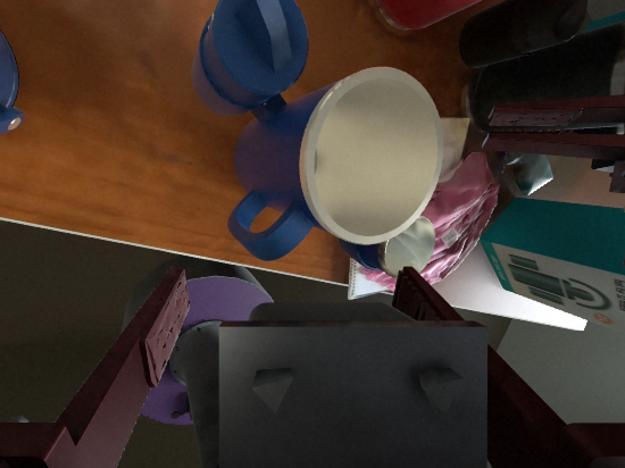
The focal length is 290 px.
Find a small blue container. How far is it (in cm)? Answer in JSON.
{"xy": [269, 26], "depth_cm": 18.3}
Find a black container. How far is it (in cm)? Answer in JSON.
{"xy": [542, 26], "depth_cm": 34.3}
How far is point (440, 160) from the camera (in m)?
0.236
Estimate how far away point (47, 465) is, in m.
0.053
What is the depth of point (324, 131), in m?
0.360
